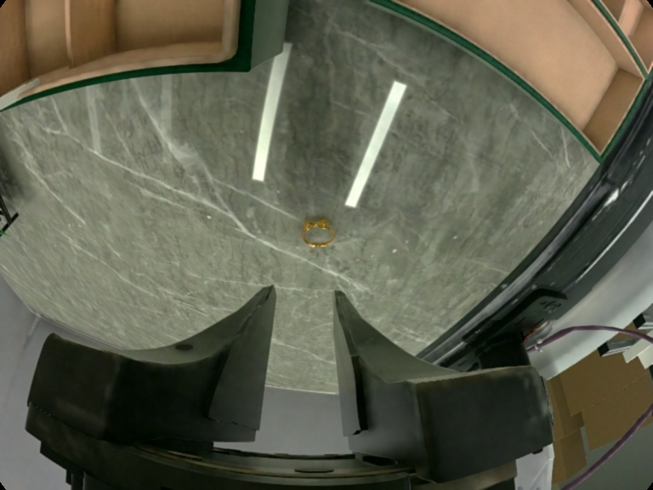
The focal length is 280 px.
### Tell me how far into the scene the gold ring seen at <308, 226> sits, measured from the camera.
A: 103 mm
B: 166 mm
C: 64 mm
B

### Does the gold ring seen at <308, 226> have a width larger than 40 mm?
A: No
B: Yes
A

